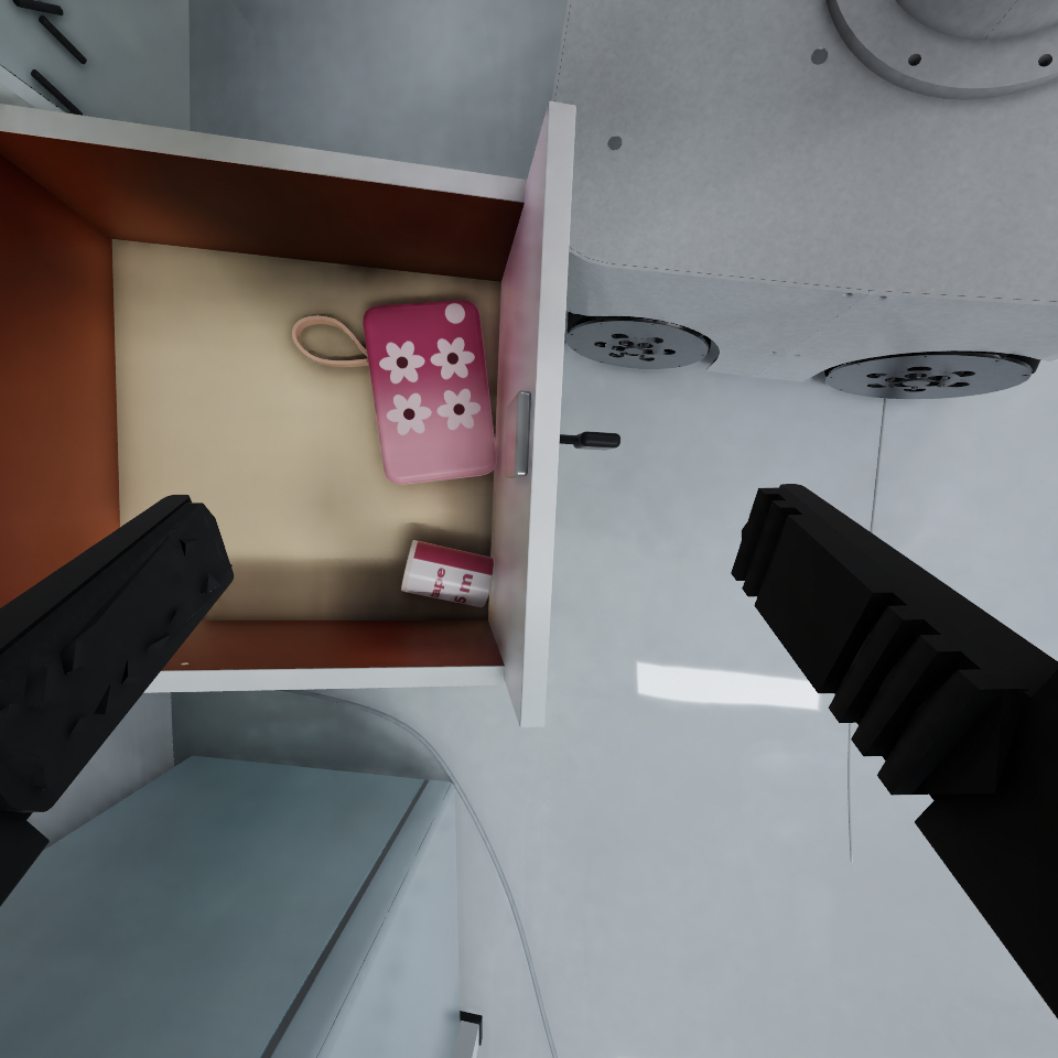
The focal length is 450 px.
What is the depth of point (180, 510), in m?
0.06
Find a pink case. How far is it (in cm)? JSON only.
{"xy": [412, 371], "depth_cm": 32.6}
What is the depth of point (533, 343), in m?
0.22
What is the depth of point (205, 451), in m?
0.34
